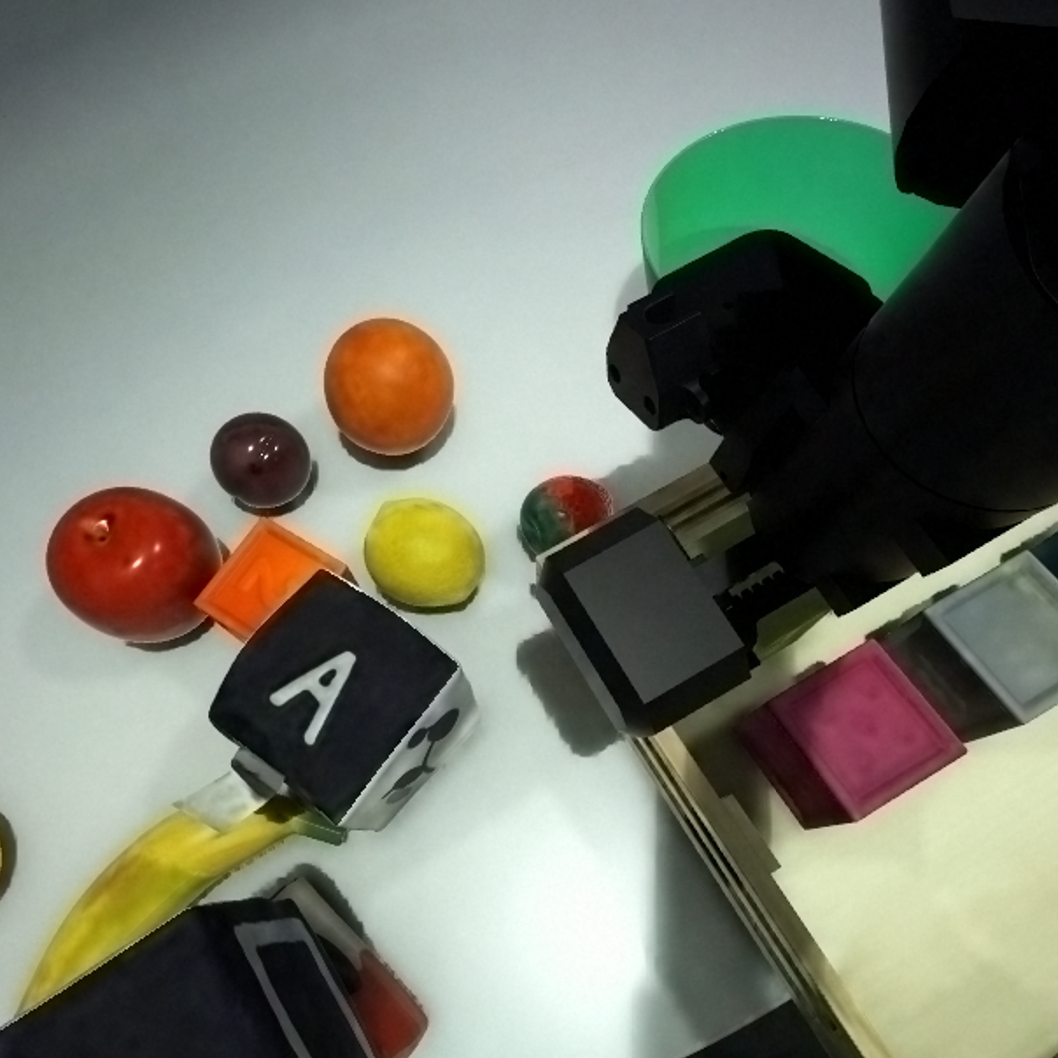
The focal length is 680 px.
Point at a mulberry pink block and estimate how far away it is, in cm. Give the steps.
Position in the image: (822, 736)
Opposite edges: (773, 786), (920, 693)
Apparent size = √((920 − 773)² + (786 − 693)²) = 174 px
Actual size ≈ 7.3 cm
Distance = focal length × actual size / apparent size = 680 × 7.3 / 174 = 28.5 cm
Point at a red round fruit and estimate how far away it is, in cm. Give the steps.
Position in the image: (153, 568)
Opposite edges: (111, 637), (153, 490)
Apparent size = √((153 − 111)² + (637 − 490)²) = 153 px
Actual size ≈ 7.4 cm
Distance = focal length × actual size / apparent size = 680 × 7.4 / 153 = 32.9 cm
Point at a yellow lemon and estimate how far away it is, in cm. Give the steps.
Position in the image: (437, 552)
Opposite edges: (364, 551), (484, 551)
Apparent size = 484 − 364 = 120 px
Actual size ≈ 5.9 cm
Distance = focal length × actual size / apparent size = 680 × 5.9 / 120 = 33.4 cm
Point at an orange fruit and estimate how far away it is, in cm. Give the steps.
Position in the image: (389, 359)
Opposite edges: (388, 319), (388, 455)
Apparent size = 455 − 319 = 136 px
Actual size ≈ 6.8 cm
Distance = focal length × actual size / apparent size = 680 × 6.8 / 136 = 34.0 cm
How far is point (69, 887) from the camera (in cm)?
33.0
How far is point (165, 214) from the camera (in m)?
0.492
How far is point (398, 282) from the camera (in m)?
0.449
